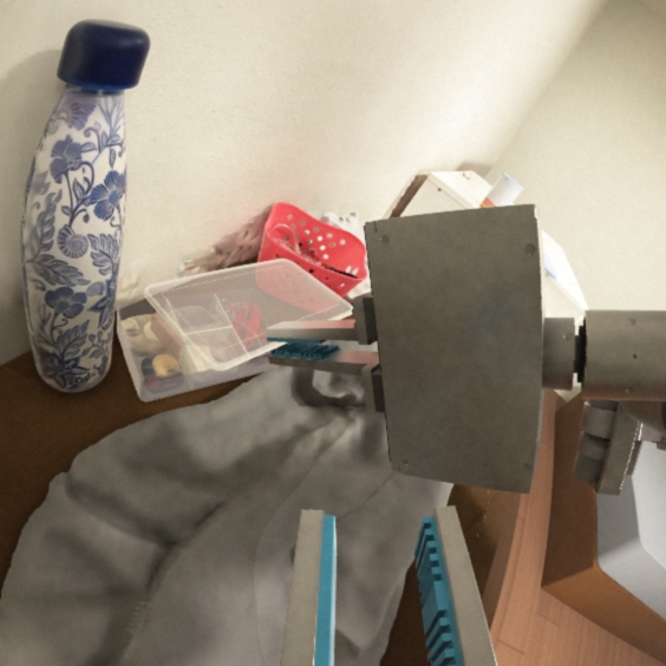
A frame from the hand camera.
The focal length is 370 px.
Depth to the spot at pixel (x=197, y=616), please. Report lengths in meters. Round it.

0.17 m

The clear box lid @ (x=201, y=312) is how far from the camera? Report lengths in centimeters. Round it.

25 cm

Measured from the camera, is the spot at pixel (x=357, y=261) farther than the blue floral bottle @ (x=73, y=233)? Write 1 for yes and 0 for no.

1

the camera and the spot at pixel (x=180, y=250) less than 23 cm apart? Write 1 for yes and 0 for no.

0

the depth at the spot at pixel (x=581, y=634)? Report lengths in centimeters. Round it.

104 cm

